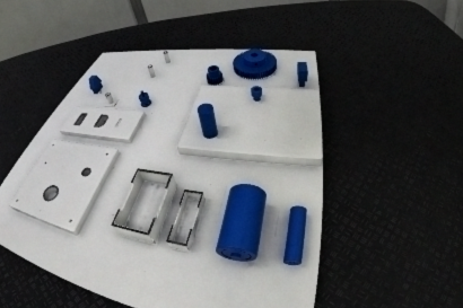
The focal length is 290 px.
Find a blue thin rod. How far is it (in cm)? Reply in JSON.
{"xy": [295, 253], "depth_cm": 19.7}
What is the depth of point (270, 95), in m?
0.34
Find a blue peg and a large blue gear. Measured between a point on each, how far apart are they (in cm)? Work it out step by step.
Blue peg: at (206, 110), depth ≈ 28.7 cm
Large blue gear: at (263, 68), depth ≈ 38.7 cm
Offset across the image ≈ 10.2 cm
Depth offset = 38.7 - 28.7 = 10.0 cm
Distance = √(offset across the image² + depth offset²) = √(10.2² + 10.0²) = 14.3 cm
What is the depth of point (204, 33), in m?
0.53
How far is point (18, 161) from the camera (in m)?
0.35
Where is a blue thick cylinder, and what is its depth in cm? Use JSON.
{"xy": [246, 216], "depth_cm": 21.3}
